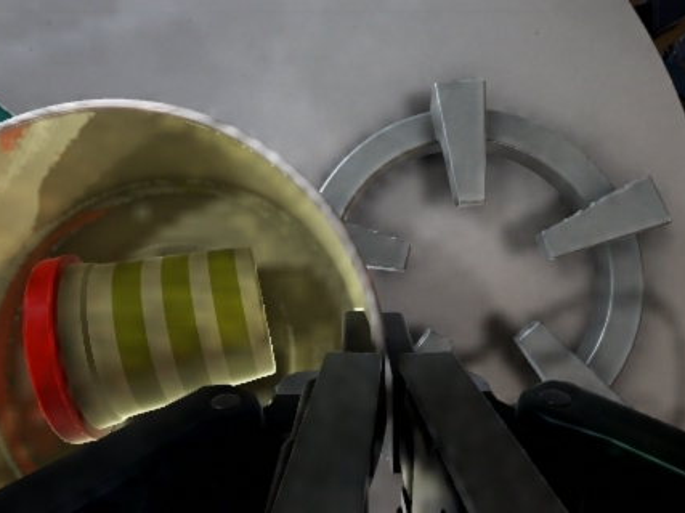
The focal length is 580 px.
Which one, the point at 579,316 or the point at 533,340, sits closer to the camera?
the point at 533,340

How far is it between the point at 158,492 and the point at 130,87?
0.186 meters

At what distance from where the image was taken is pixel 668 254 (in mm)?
228

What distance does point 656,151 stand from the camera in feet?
0.761

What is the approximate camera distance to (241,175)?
16.7 cm

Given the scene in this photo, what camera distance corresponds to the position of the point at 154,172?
17.9cm

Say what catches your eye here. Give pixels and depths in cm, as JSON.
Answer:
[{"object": "striped container", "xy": [207, 329], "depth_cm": 14.4}]

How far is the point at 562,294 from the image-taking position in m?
0.226

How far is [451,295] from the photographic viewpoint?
8.90 inches

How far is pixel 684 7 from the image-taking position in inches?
42.48

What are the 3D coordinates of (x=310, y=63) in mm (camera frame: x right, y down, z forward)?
(-13, -78, 235)

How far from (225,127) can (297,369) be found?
3.29 inches

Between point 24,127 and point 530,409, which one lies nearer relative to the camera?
point 530,409

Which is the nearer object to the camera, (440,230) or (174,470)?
(174,470)

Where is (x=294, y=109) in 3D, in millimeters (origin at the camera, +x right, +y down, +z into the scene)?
(-19, -59, 233)

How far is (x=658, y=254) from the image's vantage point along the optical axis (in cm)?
22.8

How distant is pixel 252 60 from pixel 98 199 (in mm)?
90

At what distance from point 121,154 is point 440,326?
13.1 cm
